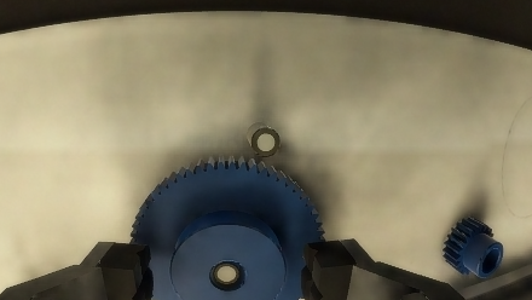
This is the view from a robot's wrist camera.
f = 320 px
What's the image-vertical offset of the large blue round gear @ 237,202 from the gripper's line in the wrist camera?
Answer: 0.7 in up
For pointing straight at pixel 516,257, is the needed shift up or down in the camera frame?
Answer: Down
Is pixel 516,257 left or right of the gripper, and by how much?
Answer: 6.0 in right
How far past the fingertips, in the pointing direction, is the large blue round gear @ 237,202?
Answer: 0.2 in
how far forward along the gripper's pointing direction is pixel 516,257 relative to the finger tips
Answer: 0.6 in
